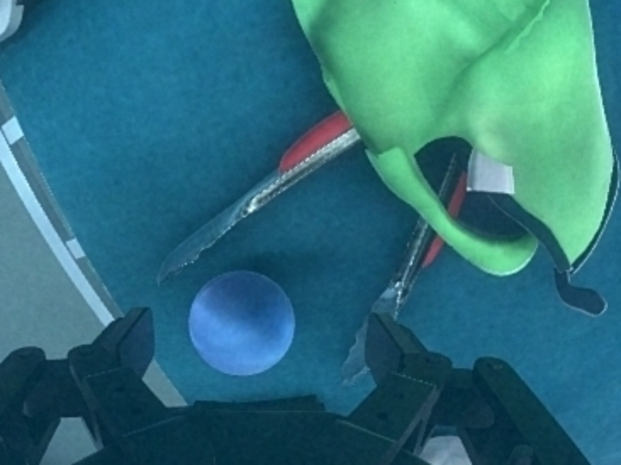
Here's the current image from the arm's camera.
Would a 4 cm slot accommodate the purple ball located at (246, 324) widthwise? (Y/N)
N.
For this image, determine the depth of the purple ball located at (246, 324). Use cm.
19
